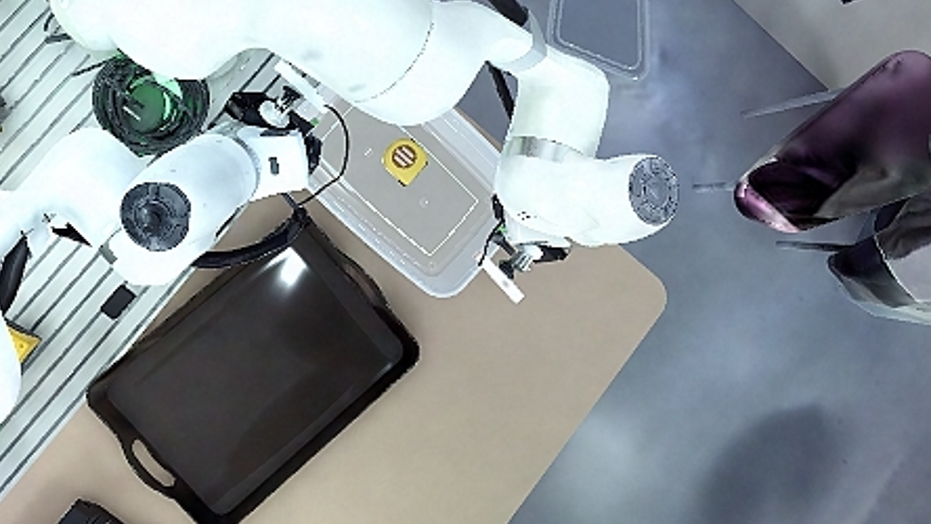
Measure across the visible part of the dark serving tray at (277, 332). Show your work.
Physical size ≈ 28.4 cm
Edge pixels: (189, 299), (318, 452)
Size in pixels = sqrt((318 - 189)^2 + (452 - 299)^2) = 200 px
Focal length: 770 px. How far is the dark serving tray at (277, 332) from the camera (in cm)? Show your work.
Distance from the camera = focal length * physical size / size in pixels = 770 * 28.4 / 200 = 109.3 cm
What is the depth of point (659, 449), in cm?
216.0
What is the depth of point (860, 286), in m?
1.883
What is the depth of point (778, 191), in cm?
154.4
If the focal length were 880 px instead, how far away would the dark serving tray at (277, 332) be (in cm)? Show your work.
Distance from the camera = focal length * physical size / size in pixels = 880 * 28.4 / 200 = 125.0 cm
